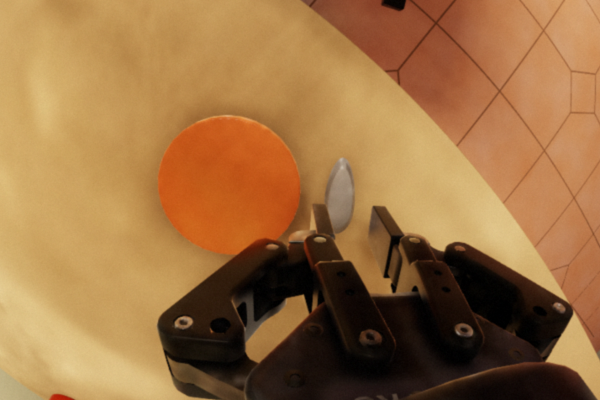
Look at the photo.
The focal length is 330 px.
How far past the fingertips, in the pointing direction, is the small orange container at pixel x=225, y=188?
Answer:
0.7 cm
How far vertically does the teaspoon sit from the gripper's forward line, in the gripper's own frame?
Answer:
0.9 cm up
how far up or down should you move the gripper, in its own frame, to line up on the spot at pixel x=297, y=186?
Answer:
1.7 cm up
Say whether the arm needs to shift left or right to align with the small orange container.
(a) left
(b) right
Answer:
a
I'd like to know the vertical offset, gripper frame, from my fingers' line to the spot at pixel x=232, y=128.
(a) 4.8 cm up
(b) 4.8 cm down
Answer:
a
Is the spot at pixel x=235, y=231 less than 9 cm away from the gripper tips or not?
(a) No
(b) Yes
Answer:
b
